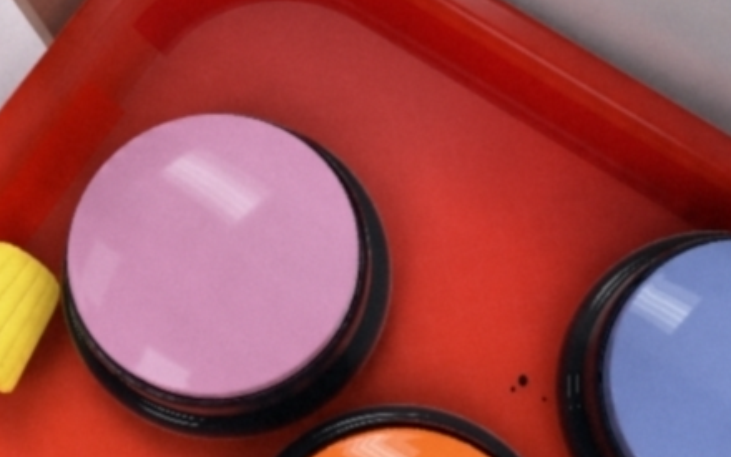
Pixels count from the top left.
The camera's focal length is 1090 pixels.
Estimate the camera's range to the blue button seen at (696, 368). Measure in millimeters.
254 millimeters
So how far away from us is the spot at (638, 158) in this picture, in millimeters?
304 millimeters
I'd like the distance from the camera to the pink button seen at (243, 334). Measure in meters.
0.259 meters
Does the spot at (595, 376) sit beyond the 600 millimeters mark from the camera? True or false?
False
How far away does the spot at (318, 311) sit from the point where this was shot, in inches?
10.3 inches
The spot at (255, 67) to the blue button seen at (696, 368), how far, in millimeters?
149 millimeters
